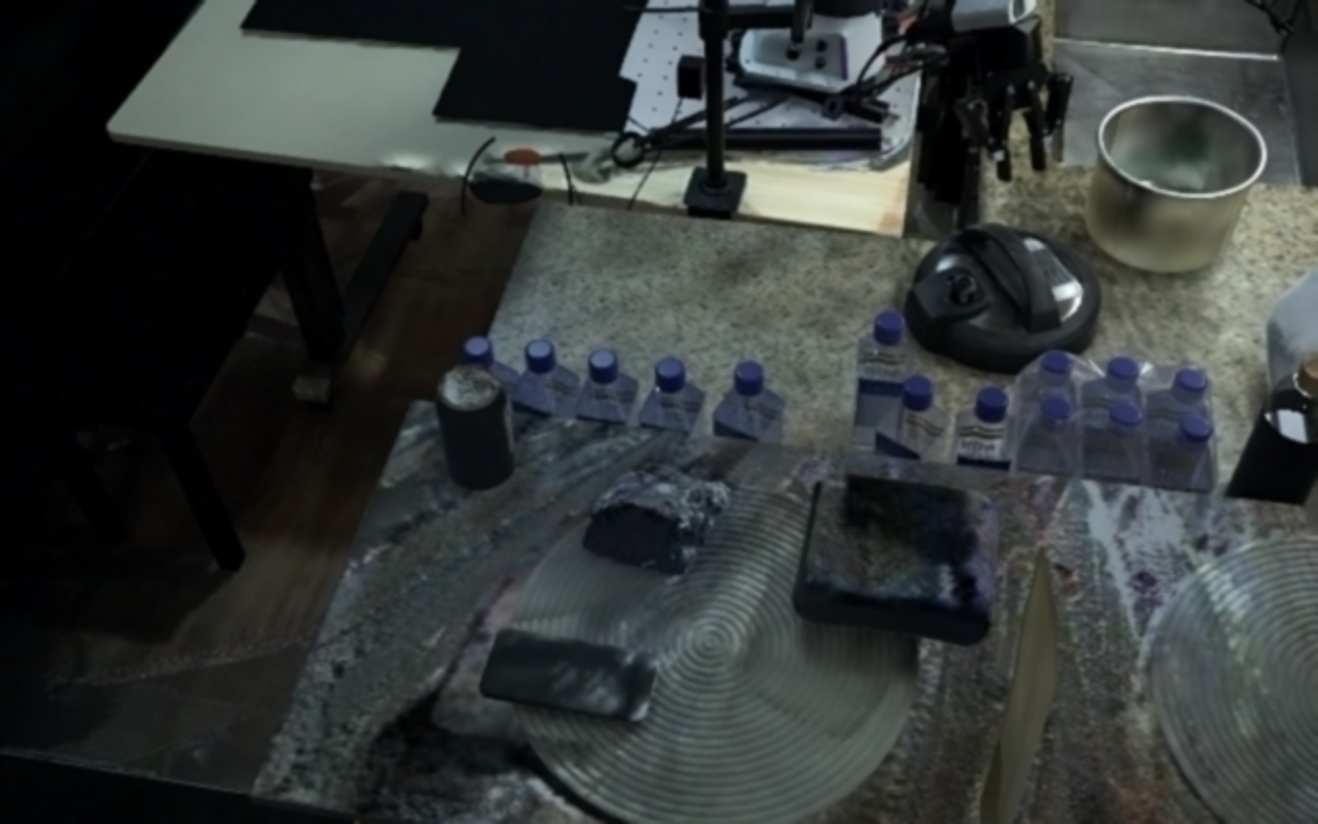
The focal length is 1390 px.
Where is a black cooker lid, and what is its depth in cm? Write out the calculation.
Position in the image: (1061, 305)
Edge pixels: (916, 270), (1097, 330)
Size in the image = √((1097 − 916)² + (330 − 270)²) = 191 px
True size ≈ 22.2 cm
Depth = focal length × true size ÷ size in the image = 1390 × 22.2 ÷ 191 = 161.6 cm
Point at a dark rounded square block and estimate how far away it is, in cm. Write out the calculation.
Position in the image: (882, 575)
Edge pixels: (803, 543), (996, 571)
Size in the image = √((996 − 803)² + (571 − 543)²) = 195 px
True size ≈ 17.3 cm
Depth = focal length × true size ÷ size in the image = 1390 × 17.3 ÷ 195 = 123.3 cm
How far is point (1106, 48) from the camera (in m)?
2.297
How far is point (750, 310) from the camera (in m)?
1.708
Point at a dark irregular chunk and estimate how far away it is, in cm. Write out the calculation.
Position in the image: (678, 505)
Edge pixels: (597, 500), (708, 535)
Size in the image = √((708 − 597)² + (535 − 500)²) = 116 px
True size ≈ 11.2 cm
Depth = focal length × true size ÷ size in the image = 1390 × 11.2 ÷ 116 = 134.2 cm
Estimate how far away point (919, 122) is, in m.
2.263
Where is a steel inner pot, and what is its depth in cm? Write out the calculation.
Position in the image: (1154, 132)
Edge pixels: (1162, 271), (1188, 97)
Size in the image = √((1188 − 1162)² + (271 − 97)²) = 176 px
True size ≈ 22.7 cm
Depth = focal length × true size ÷ size in the image = 1390 × 22.7 ÷ 176 = 179.3 cm
